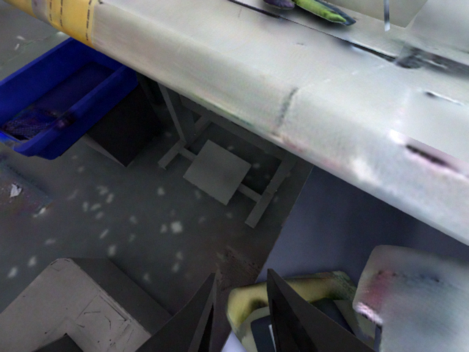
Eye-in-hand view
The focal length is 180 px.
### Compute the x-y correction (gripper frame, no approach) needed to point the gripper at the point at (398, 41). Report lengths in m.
0.17 m to the right / 0.18 m up

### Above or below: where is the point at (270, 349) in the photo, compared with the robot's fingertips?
below

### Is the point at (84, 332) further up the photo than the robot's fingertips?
no

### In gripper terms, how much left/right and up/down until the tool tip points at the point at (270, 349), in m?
0.05 m to the right / 0.24 m down

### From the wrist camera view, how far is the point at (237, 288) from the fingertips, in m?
about 0.24 m

